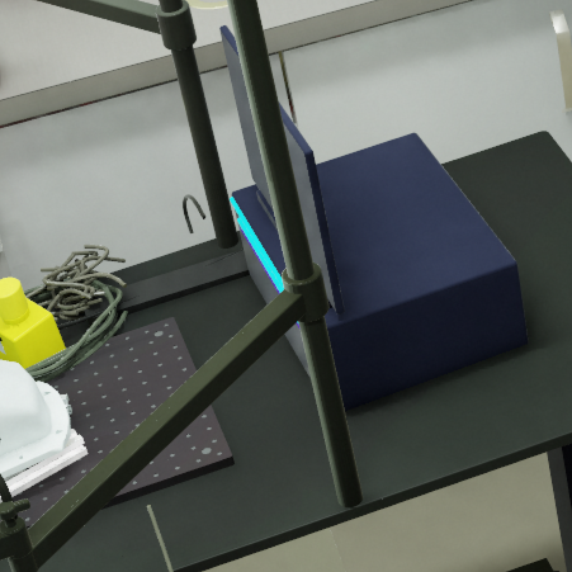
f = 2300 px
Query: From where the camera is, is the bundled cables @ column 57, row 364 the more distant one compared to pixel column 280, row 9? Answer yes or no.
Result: no
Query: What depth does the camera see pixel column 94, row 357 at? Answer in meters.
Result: Looks like 2.84 metres.
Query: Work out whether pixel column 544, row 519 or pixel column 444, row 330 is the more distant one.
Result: I think pixel column 544, row 519.
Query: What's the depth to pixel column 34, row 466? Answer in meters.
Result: Estimated at 2.65 metres.
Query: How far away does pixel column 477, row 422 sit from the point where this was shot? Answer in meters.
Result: Roughly 2.61 metres.
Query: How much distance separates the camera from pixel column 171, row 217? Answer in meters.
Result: It's about 3.37 metres away.
